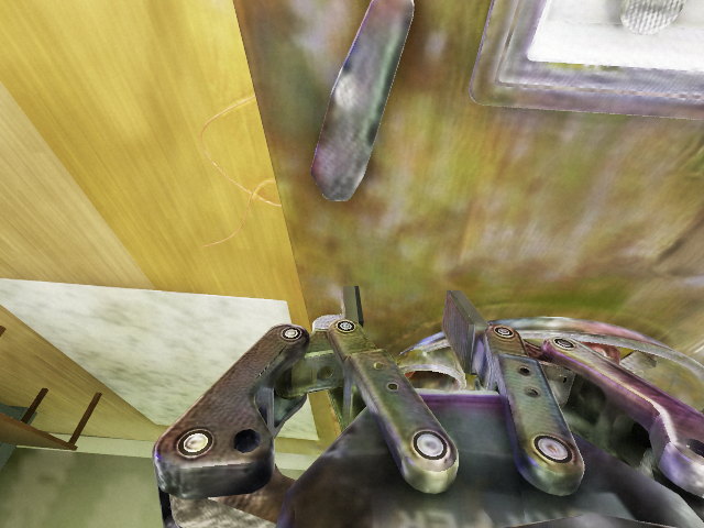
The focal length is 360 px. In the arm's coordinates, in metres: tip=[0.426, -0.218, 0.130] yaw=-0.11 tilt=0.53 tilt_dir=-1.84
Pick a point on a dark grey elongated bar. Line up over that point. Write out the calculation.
Dark grey elongated bar: at (359, 73)
Where the gripper would land: (400, 203)
Error right in the image ≈ -0.032 m
Error up in the image ≈ 0.079 m
Image right, in the arm's axes = (cos(yaw), sin(yaw)) = (cos(-0.11), sin(-0.11)) = (0.994, -0.110)
Image up, in the arm's axes = (-sin(yaw), cos(yaw)) = (0.110, 0.994)
Move = error right · image right + error up · image up = -0.032 · (0.994, -0.110) + 0.079 · (0.110, 0.994) = (-0.023, 0.082) m
Goal = tip + move = (0.426, -0.218) + (-0.023, 0.082) = (0.403, -0.136) m
Length of the move = √((-0.023)² + 0.082²) = 0.085 m
Lined up before the move (within 0.02 m)? 0.085 ≥ 0.02, so no
